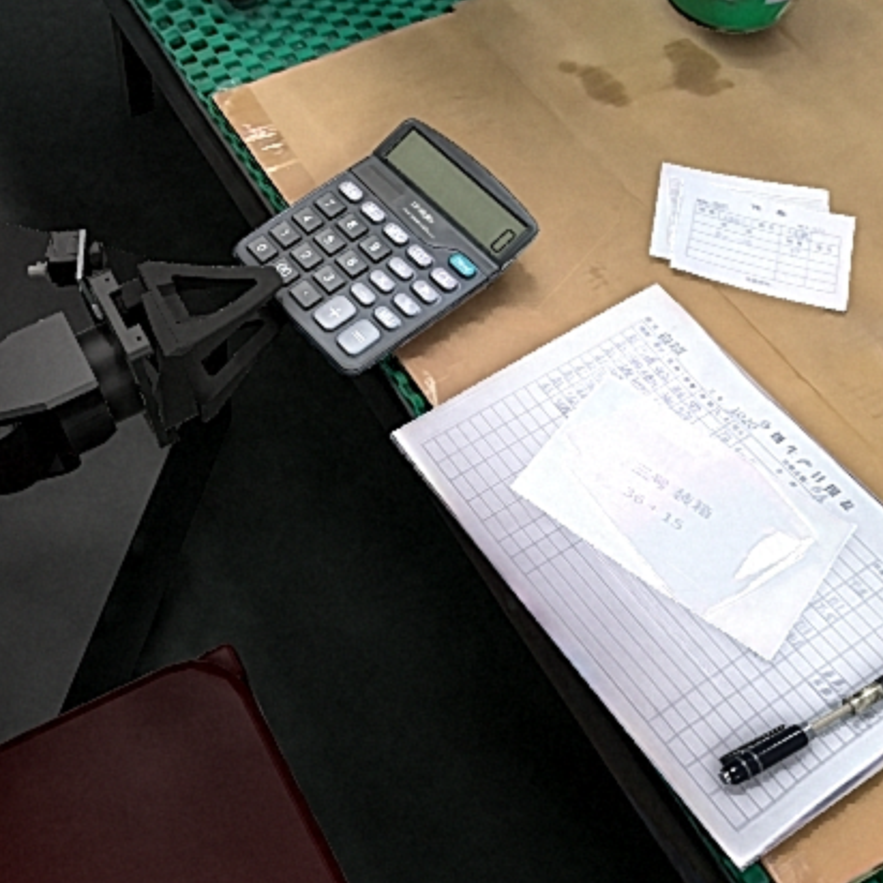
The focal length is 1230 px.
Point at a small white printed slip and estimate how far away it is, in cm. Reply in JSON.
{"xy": [768, 232], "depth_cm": 76.0}
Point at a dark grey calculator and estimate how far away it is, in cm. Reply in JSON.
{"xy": [393, 221], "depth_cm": 74.1}
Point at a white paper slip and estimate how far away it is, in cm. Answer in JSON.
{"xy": [734, 545], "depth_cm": 62.8}
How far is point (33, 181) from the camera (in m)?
1.847
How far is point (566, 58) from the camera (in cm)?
85.8
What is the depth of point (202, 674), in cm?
92.0
